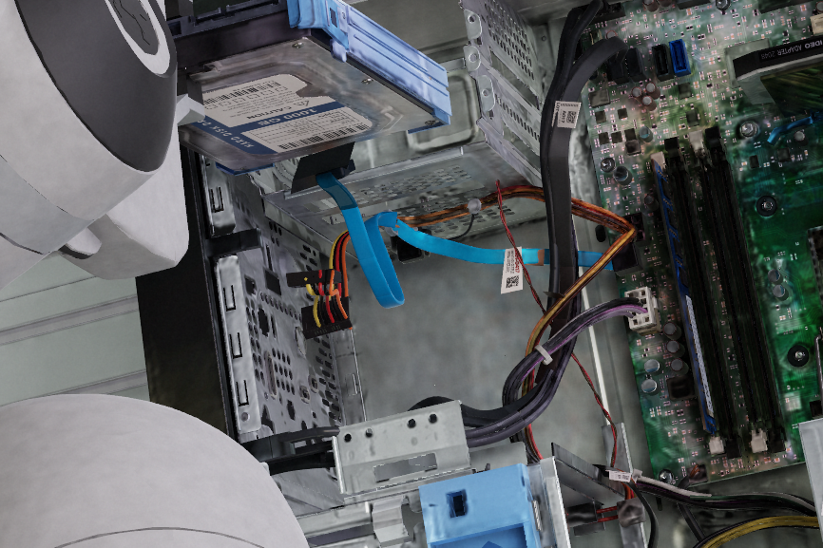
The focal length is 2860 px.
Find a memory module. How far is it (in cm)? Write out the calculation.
Position in the image: (681, 287)
Opposite edges: (658, 163), (711, 434)
Size in pixels = sqrt((711 - 658)^2 + (434 - 163)^2) = 276 px
Actual size ≈ 13.4 cm
Depth = focal length * actual size / size in pixels = 2860 * 13.4 / 276 = 138.9 cm
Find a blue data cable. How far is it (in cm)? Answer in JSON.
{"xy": [390, 293], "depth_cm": 128.0}
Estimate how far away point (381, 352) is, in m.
1.44
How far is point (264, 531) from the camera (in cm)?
71.8
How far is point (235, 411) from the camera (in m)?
1.27
